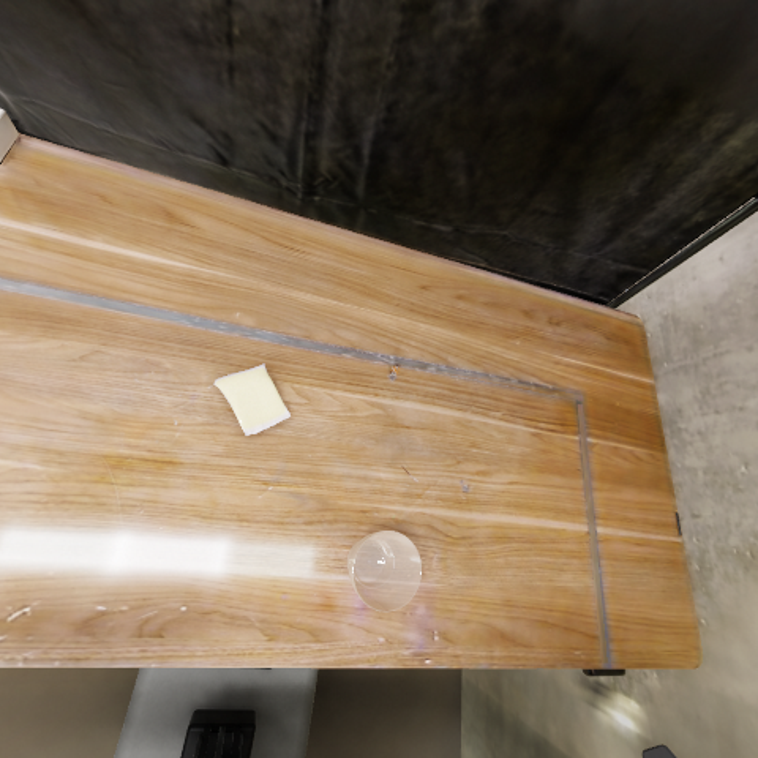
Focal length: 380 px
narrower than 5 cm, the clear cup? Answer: no
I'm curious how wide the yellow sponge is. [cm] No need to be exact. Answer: 7 cm
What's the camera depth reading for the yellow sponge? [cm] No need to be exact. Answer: 57 cm
